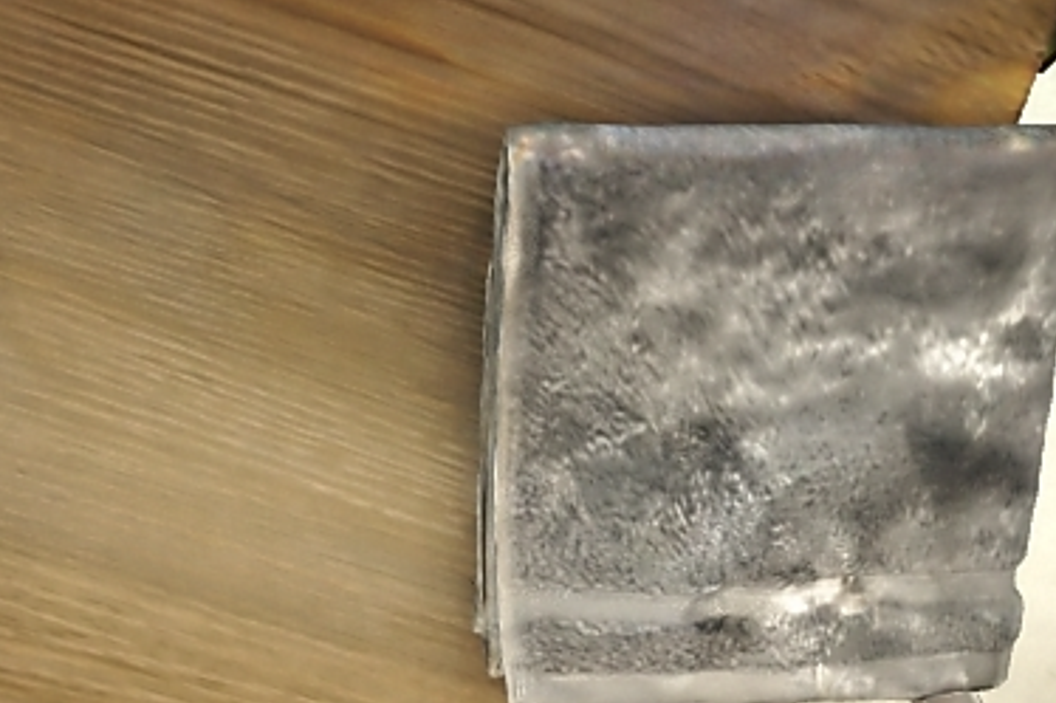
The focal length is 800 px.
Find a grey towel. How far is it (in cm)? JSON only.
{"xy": [667, 402], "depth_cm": 21.7}
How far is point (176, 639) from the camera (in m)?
0.24
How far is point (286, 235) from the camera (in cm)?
23.0
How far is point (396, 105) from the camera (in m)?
0.23
